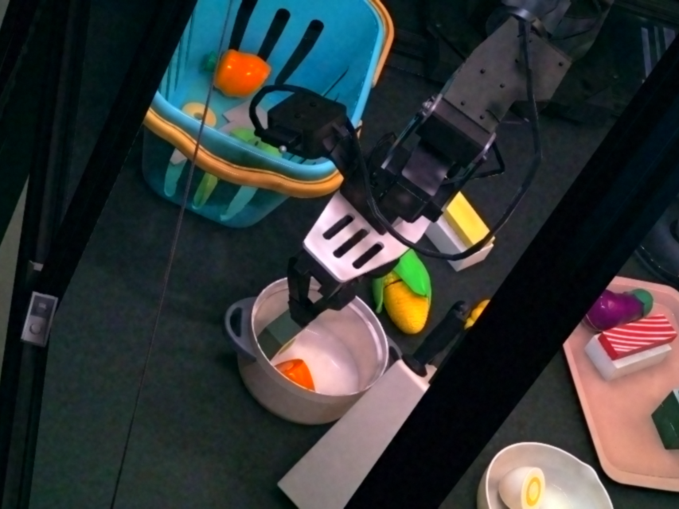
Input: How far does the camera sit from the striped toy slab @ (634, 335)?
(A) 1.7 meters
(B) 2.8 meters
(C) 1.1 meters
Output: (A) 1.7 meters
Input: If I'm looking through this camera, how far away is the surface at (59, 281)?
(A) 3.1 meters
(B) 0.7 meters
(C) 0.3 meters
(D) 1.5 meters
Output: (D) 1.5 meters
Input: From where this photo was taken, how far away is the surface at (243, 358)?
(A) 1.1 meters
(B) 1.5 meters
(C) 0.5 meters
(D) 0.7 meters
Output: (B) 1.5 meters
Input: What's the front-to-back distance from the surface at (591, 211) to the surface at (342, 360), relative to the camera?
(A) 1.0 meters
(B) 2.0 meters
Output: (A) 1.0 meters
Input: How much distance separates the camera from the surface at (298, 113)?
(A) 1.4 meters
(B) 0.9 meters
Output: (A) 1.4 meters
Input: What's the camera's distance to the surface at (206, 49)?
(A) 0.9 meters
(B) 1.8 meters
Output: (B) 1.8 meters
